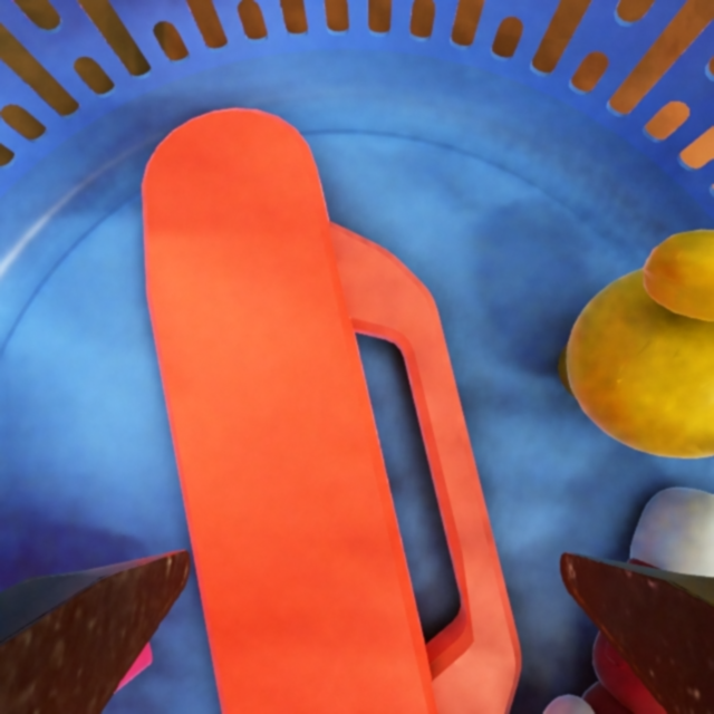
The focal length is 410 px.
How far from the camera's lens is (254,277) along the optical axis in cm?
15.5

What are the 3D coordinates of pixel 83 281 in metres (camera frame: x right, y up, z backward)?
(-0.122, 0.034, -0.183)

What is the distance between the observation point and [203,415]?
152 mm

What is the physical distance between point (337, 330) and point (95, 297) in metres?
0.114

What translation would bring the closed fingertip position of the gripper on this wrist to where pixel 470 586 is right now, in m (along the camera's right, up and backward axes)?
(0.036, -0.032, -0.043)

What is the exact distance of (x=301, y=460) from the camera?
14.9 cm

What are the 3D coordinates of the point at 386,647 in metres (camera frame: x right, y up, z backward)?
(0.010, -0.101, -0.142)

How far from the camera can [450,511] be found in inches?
5.86

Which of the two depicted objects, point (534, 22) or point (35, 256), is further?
point (35, 256)

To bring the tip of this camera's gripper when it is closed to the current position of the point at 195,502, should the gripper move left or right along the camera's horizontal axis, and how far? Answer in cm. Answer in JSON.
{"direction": "left", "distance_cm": 6.3}

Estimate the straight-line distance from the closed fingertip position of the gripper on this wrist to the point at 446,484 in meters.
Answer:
0.054

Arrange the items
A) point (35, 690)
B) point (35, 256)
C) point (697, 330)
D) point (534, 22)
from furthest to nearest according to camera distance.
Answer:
point (35, 256) > point (534, 22) > point (697, 330) > point (35, 690)

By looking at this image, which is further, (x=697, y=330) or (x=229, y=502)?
(x=229, y=502)

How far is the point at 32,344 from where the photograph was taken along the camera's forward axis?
0.182 meters

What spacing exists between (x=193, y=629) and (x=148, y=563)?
119 millimetres

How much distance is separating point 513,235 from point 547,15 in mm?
74

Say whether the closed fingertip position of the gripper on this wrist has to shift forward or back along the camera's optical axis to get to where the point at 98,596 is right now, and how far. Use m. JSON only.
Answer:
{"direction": "back", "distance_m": 0.040}

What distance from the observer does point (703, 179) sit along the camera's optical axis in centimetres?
15.1

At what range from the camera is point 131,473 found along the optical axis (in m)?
0.175

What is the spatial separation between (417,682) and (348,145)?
21.1 cm

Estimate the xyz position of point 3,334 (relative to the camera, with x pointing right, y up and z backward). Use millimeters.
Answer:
(-160, 10, -186)

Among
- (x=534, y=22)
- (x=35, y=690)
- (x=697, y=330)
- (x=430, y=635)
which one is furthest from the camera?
(x=430, y=635)

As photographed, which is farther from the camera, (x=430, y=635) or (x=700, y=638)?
(x=430, y=635)

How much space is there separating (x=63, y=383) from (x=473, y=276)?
0.604 feet

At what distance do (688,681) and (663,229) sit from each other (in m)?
0.171

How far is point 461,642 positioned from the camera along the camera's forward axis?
146 millimetres

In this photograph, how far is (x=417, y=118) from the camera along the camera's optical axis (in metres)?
0.185
